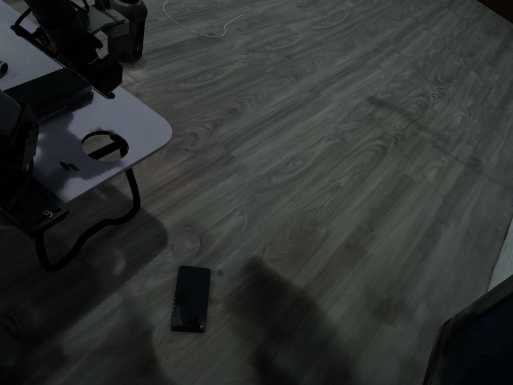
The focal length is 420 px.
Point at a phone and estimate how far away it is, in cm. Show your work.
Position in the image: (188, 285)
Opposite edges: (174, 296), (208, 299)
Size in the image = sqrt((208 - 174)^2 + (299 - 296)^2) = 34 px
True size ≈ 7.4 cm
Distance from the camera = focal length * true size / size in the image = 420 * 7.4 / 34 = 91.4 cm
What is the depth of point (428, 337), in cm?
112.6
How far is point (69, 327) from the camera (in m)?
0.834
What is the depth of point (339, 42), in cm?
199.7
